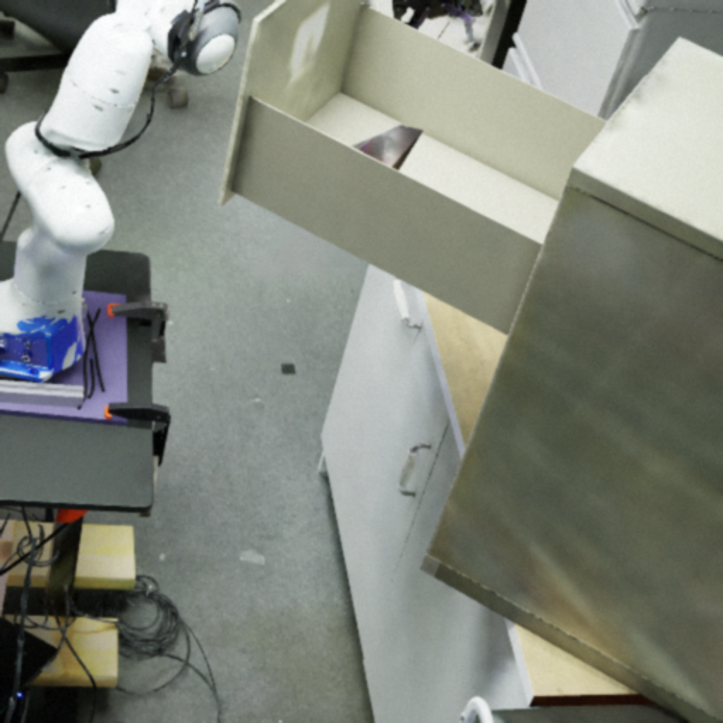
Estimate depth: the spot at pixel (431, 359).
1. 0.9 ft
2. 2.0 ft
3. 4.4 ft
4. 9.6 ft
4.
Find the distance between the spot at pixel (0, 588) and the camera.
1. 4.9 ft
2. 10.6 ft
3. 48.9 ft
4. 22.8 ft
2.
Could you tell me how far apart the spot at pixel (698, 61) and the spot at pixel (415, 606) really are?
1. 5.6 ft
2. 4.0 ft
2.
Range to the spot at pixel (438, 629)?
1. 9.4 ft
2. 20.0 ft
1.
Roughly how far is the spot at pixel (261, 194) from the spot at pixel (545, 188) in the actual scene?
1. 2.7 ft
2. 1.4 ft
2.
